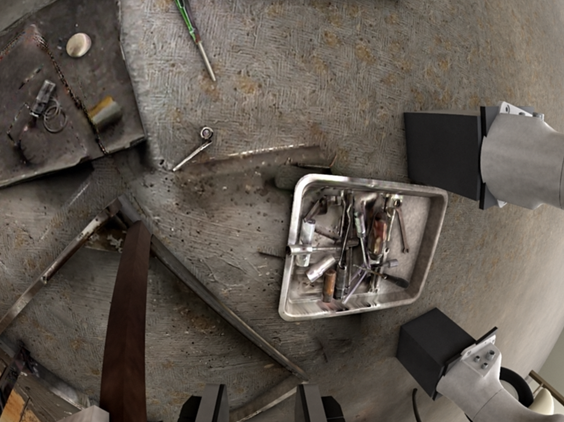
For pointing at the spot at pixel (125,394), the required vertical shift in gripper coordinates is down.
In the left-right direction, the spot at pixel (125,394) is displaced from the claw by 10.1 cm left.
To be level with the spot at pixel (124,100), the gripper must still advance 33.8 cm.
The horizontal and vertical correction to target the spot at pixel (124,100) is 21.1 cm left and 18.7 cm up.
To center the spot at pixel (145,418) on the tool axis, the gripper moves 8.9 cm left and 9.8 cm down.
